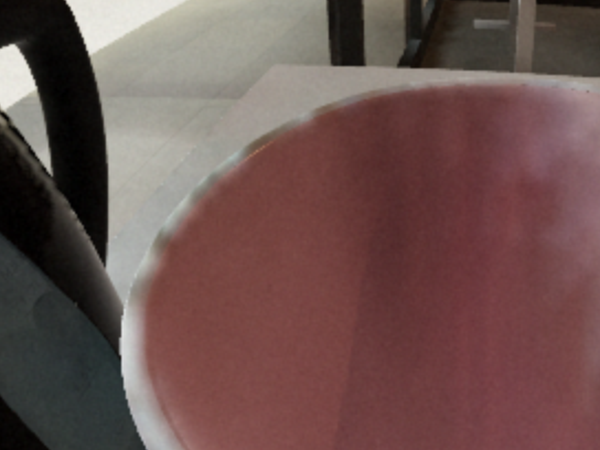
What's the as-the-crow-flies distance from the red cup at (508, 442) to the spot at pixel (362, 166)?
8.1 cm.

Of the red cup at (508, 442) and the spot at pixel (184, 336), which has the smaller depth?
The spot at pixel (184, 336).

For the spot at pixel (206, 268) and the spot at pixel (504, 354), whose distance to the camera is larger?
The spot at pixel (504, 354).

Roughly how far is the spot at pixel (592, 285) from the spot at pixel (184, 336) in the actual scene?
7.6 cm.

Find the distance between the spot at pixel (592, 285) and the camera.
10.4 cm.

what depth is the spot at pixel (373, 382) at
13.1 cm.

